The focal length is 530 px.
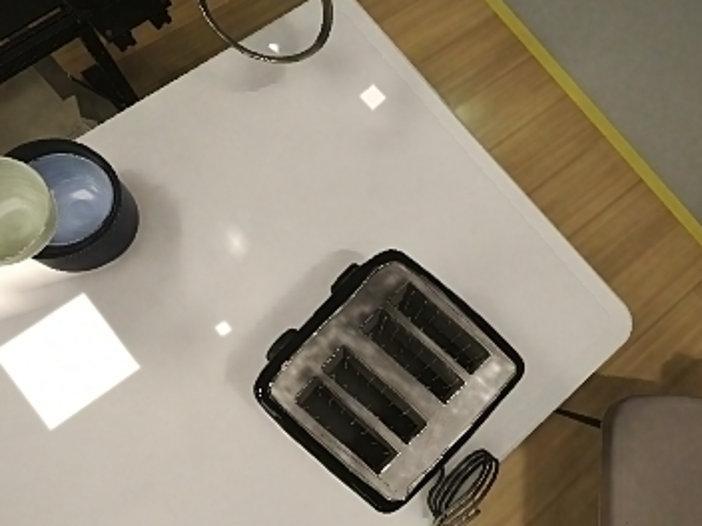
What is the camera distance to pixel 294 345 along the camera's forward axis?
0.615 meters

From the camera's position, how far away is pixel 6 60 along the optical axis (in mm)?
1010

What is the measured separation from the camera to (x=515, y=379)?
59.5 cm

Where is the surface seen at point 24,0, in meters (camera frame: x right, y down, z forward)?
(-0.510, -0.414, 1.038)

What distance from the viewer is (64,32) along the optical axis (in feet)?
3.405

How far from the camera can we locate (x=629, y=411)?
0.985m

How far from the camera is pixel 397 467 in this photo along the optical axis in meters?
0.566

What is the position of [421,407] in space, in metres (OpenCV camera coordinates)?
(0.091, 0.174, 0.586)

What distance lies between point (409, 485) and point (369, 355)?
154 millimetres

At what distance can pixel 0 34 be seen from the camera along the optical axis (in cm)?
101.8

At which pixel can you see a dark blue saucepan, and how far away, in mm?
(108, 240), 774 mm

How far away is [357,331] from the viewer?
616mm
